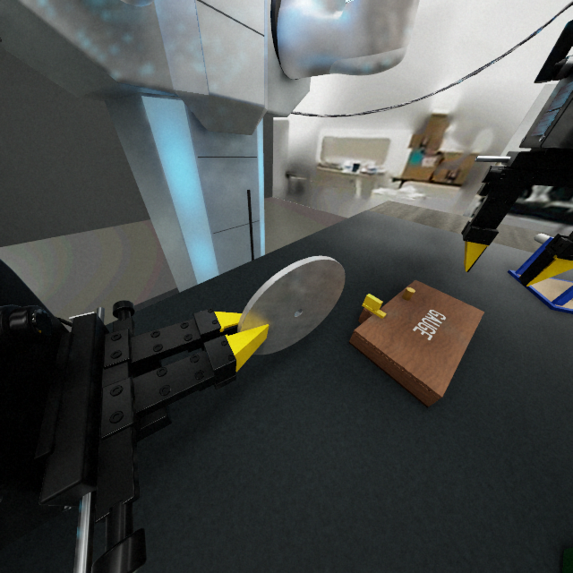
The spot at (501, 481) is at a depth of 172mm.
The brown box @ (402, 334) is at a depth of 262mm.
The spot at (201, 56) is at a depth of 312mm.
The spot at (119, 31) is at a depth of 264mm.
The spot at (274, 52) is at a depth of 425mm.
